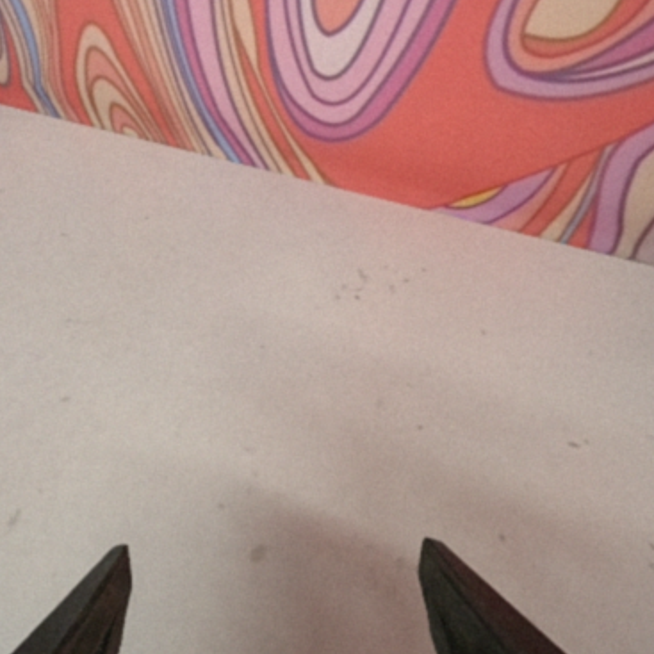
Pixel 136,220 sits 29.1 centimetres from the camera.
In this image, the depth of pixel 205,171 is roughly 38.2 centimetres.
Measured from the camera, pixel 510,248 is 39.6 centimetres away.
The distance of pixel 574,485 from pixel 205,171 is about 41.7 centimetres.
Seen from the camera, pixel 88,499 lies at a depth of 13.8 centimetres.
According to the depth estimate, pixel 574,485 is 21.9 centimetres from the camera.
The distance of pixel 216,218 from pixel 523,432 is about 29.3 centimetres.
